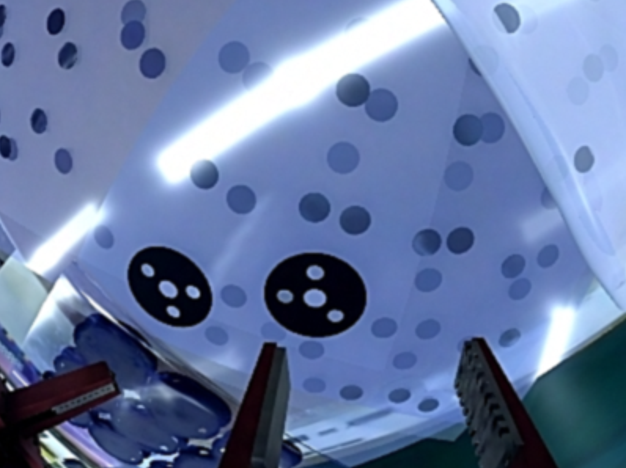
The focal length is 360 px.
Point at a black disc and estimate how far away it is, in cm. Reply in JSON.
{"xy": [301, 281], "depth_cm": 15.7}
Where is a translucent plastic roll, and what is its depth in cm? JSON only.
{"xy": [573, 104], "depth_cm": 9.9}
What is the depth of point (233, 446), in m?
0.065
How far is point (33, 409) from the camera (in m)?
0.117
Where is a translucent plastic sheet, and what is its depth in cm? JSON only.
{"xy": [87, 3], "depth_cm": 12.0}
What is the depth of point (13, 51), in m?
0.123
